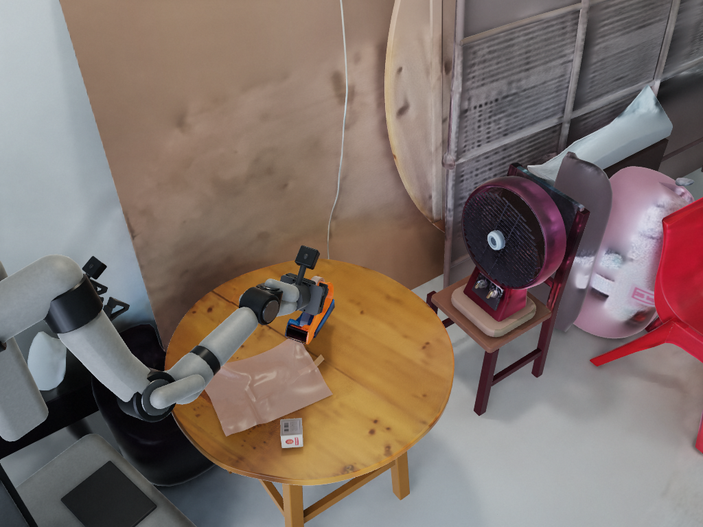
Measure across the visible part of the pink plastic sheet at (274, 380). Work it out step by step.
Physical span ~ 24.3 cm
Edge pixels: (213, 406), (314, 364)
Span in the image = sqrt((314 - 213)**2 + (406 - 364)**2) = 109 px
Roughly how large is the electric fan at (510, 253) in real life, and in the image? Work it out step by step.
Physical span ~ 45.6 cm
Edge pixels: (500, 336), (521, 177)
Span in the image = sqrt((521 - 500)**2 + (336 - 177)**2) = 160 px
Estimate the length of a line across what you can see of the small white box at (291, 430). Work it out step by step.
Physical span ~ 5.9 cm
Edge pixels: (291, 418), (292, 447)
Span in the image = sqrt((292 - 291)**2 + (447 - 418)**2) = 29 px
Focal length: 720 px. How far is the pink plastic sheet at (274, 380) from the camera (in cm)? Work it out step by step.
Distance = focal length * physical span / span in the image = 720 * 24.3 / 109 = 160.5 cm
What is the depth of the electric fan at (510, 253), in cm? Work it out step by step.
Distance = focal length * physical span / span in the image = 720 * 45.6 / 160 = 205.2 cm
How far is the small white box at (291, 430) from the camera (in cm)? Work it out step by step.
Distance = focal length * physical span / span in the image = 720 * 5.9 / 29 = 146.5 cm
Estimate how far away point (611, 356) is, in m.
2.318
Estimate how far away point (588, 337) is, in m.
2.469
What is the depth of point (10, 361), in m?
1.256
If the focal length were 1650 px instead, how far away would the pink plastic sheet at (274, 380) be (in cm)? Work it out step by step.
Distance = focal length * physical span / span in the image = 1650 * 24.3 / 109 = 367.8 cm
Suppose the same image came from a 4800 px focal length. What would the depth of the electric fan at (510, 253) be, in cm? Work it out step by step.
Distance = focal length * physical span / span in the image = 4800 * 45.6 / 160 = 1368.0 cm
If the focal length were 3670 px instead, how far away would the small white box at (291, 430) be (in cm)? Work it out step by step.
Distance = focal length * physical span / span in the image = 3670 * 5.9 / 29 = 746.7 cm
